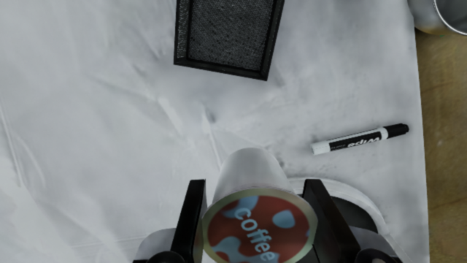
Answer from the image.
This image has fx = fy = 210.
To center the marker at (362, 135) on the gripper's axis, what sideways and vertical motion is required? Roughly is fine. right: 17 cm / down: 5 cm
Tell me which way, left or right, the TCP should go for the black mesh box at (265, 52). right
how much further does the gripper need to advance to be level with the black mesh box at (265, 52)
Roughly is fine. 19 cm
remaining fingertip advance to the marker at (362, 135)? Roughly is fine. 18 cm
